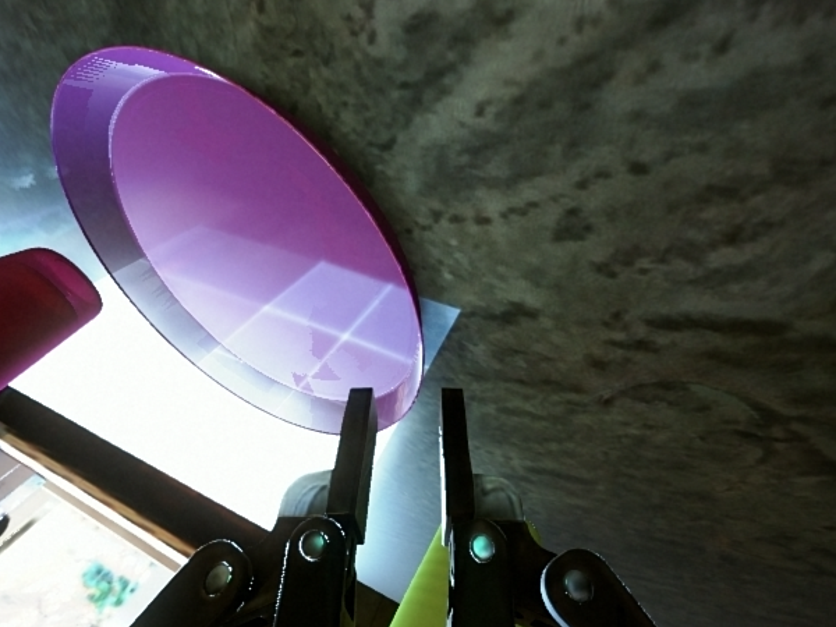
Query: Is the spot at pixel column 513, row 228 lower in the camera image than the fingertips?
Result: No.
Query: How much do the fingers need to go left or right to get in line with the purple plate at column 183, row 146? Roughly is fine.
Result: From here, 4 inches to the left.
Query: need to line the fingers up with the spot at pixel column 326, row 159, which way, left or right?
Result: Left, no doubt.
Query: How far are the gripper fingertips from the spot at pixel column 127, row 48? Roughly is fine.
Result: I'd put it at 5 inches.
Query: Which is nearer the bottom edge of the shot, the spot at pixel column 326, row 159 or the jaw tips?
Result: The jaw tips are closer to the bottom edge than the spot at pixel column 326, row 159.
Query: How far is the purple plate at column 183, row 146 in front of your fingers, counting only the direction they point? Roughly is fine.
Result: Approx. 3 inches.
